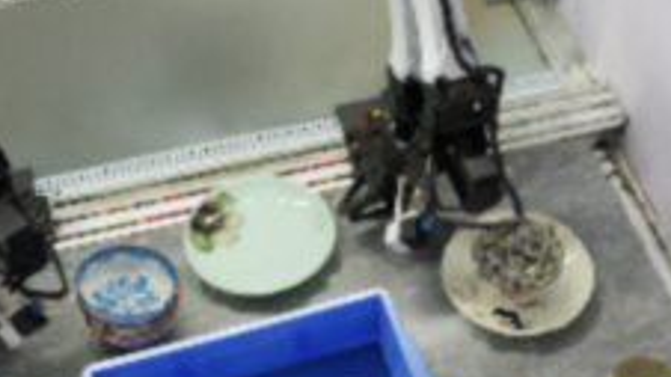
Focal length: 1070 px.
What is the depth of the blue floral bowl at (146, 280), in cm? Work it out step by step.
True size ≈ 11.7 cm
Edges: (74, 284), (177, 284)
Apparent size = 177 − 74 = 103 px
Depth = focal length × true size ÷ apparent size = 1070 × 11.7 ÷ 103 = 121.5 cm
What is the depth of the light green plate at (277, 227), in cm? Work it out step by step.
True size ≈ 19.9 cm
Edges: (184, 235), (335, 235)
Apparent size = 335 − 184 = 151 px
Depth = focal length × true size ÷ apparent size = 1070 × 19.9 ÷ 151 = 141.0 cm
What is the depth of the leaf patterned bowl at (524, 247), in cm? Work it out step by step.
True size ≈ 11.4 cm
Edges: (478, 270), (563, 251)
Apparent size = √((563 − 478)² + (270 − 251)²) = 87 px
Depth = focal length × true size ÷ apparent size = 1070 × 11.4 ÷ 87 = 140.2 cm
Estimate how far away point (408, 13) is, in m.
1.341
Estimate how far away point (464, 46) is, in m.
1.264
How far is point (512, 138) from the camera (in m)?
1.578
